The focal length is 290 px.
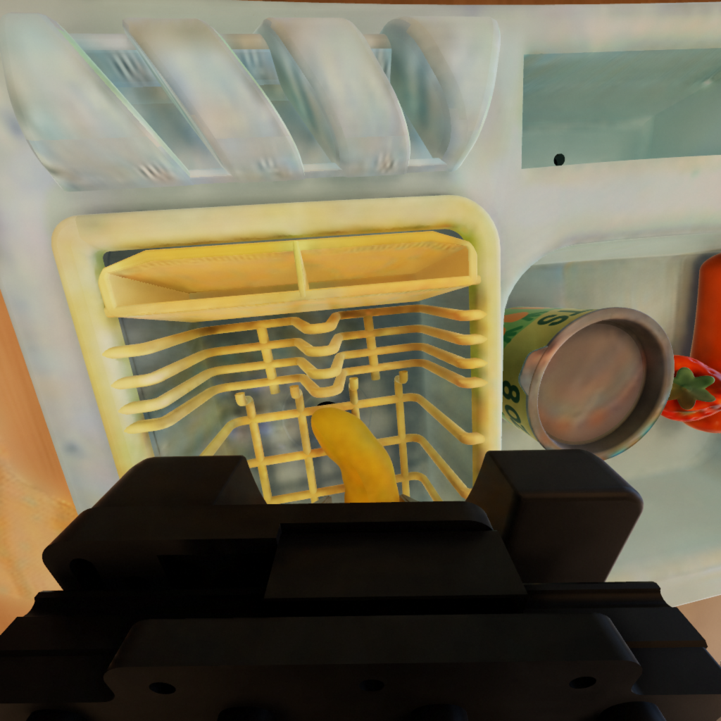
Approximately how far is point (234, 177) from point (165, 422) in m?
0.08

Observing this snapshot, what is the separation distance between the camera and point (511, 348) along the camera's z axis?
0.427 ft

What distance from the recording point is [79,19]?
0.07 meters

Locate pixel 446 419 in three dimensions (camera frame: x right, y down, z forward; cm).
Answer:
(3.6, 2.5, 12.1)

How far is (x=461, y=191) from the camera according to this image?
0.09 meters

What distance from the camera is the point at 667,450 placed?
0.672 feet

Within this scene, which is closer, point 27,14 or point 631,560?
point 27,14

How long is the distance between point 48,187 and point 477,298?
129mm

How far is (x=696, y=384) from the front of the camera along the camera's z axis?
0.16 m

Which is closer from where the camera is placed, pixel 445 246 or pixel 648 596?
pixel 648 596

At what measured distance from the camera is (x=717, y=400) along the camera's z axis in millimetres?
151

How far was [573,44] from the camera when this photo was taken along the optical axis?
89 mm

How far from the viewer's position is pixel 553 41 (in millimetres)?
88

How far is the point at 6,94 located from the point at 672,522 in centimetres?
33.3

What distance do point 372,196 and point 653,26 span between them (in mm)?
105

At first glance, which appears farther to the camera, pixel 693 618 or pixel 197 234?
pixel 693 618

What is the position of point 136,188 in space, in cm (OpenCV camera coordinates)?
(-6.4, -4.9, 8.1)
